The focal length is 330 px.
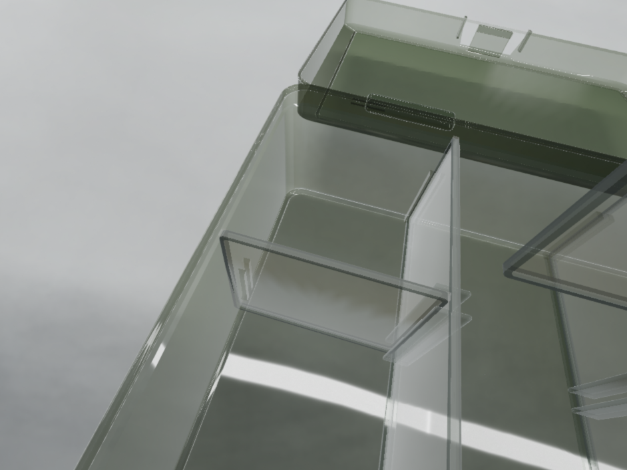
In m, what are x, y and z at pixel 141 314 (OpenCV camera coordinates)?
(-0.053, 0.025, 0.102)

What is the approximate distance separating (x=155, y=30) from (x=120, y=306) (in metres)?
0.18

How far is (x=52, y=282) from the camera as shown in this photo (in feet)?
0.34

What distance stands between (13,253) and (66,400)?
55 millimetres

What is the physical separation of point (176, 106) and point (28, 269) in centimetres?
9.5

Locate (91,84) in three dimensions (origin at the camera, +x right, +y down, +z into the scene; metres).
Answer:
(-0.110, -0.074, 0.164)

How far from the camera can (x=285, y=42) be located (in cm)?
20.8

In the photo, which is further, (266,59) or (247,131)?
(266,59)

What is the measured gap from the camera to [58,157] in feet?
0.44

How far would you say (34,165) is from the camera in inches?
5.15

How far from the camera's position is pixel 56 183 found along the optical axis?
0.13 metres

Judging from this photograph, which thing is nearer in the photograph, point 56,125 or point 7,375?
point 7,375

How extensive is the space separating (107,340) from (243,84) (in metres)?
0.14

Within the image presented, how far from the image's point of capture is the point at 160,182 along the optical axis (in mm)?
133

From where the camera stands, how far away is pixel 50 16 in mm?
197

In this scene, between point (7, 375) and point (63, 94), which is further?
point (63, 94)

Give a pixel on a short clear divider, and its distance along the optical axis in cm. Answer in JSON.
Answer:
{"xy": [293, 293], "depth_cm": 8.7}

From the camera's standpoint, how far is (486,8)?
27.3 centimetres

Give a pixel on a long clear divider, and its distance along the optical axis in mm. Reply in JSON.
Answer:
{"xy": [420, 421], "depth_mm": 69}
